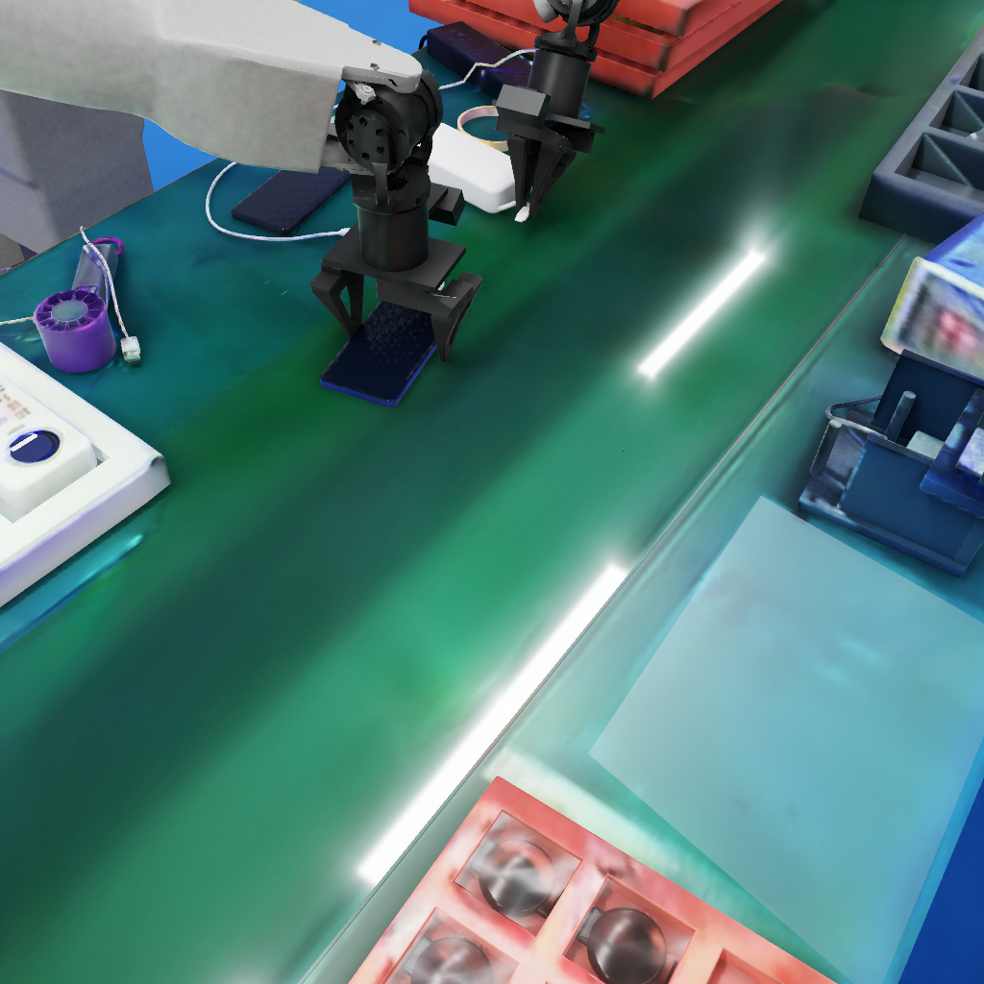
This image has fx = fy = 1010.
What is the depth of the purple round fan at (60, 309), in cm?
81.9
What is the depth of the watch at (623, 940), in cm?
53.0
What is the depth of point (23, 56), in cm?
65.9
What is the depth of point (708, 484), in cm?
82.0
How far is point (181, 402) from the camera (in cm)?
86.0
